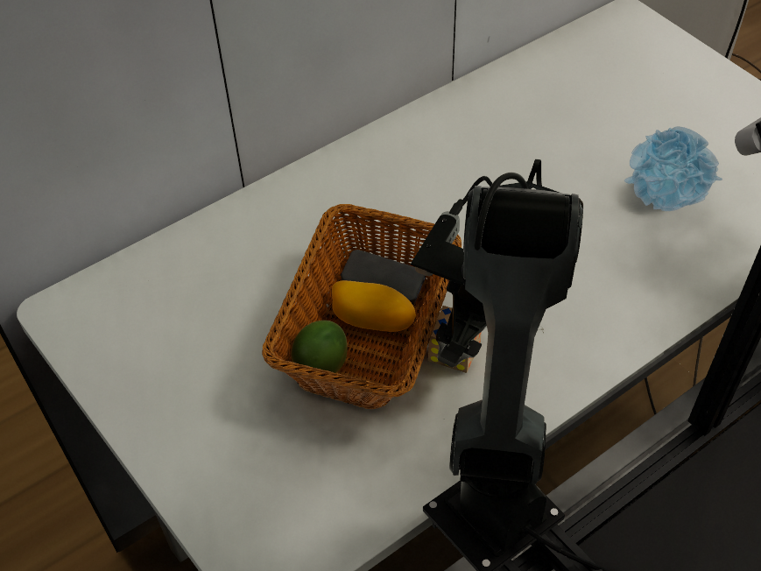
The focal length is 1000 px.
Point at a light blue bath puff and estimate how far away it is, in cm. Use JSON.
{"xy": [687, 175], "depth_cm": 141.8}
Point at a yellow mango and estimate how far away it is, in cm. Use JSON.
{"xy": [367, 305], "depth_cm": 130.2}
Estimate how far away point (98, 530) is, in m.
2.019
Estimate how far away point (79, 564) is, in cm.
197.6
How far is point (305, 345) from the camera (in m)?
1.248
